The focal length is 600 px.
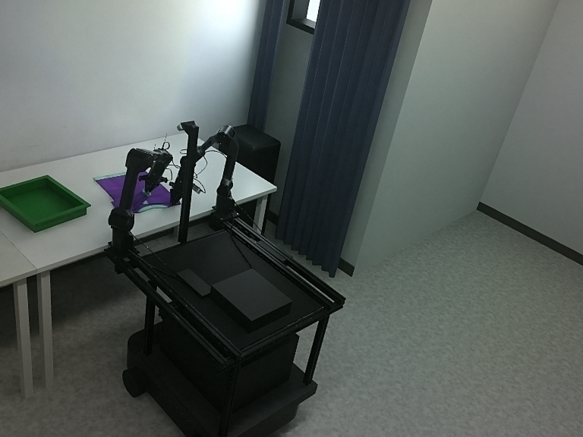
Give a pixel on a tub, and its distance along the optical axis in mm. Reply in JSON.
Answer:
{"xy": [35, 203], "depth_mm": 2787}

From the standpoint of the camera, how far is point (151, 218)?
9.411 ft

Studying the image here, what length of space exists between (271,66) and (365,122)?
0.814m

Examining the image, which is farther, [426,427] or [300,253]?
[300,253]

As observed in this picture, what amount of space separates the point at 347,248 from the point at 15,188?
2.106 meters

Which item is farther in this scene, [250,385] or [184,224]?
[184,224]

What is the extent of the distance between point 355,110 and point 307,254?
1.086 meters

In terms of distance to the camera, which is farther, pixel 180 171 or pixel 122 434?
pixel 180 171

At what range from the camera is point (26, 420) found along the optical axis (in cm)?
266.4

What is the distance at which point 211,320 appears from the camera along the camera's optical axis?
7.831 feet

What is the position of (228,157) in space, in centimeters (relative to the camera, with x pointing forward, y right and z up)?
(285.5, -30.3, 29.2)

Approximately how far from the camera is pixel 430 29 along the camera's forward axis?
3256mm

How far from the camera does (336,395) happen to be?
10.246 ft

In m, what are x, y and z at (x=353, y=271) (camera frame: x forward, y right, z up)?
(4.047, 0.420, -0.363)

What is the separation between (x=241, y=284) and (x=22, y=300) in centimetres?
90.3

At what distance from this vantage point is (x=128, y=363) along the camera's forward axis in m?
2.933

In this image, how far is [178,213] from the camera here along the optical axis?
294.7cm

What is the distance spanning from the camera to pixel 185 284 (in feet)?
8.341
